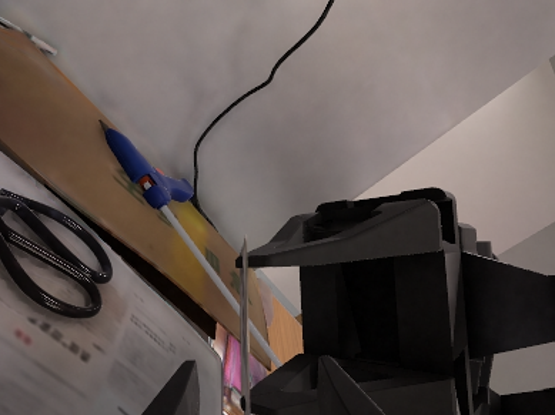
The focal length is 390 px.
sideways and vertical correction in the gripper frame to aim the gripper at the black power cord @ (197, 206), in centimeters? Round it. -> left 7 and down 11
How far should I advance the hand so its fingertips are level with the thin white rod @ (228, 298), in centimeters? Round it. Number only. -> 26
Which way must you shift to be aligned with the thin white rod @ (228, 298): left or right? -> left
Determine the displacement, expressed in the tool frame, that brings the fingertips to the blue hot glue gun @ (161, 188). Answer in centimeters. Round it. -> left 9, down 6 and forward 31
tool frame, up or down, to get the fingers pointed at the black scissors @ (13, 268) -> down
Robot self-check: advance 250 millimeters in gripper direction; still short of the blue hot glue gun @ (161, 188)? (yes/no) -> yes
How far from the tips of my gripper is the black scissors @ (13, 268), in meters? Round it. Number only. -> 0.18
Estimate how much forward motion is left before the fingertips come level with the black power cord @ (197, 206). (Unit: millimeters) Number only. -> 404
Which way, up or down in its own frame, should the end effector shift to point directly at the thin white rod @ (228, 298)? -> down
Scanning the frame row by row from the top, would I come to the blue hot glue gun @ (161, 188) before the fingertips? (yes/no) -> yes
